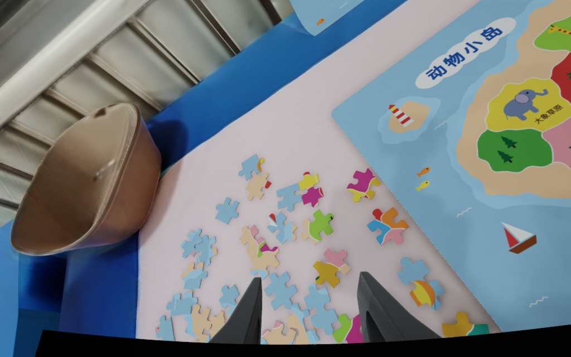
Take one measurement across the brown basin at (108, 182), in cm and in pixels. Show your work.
Physical size ~ 19.8 cm
Edge pixels: (62, 252), (136, 104)
Apparent size = sqrt((136 - 62)**2 + (252 - 104)**2) = 165 px
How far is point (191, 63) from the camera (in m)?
0.51
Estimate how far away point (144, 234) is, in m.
0.42
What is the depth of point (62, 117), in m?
0.51
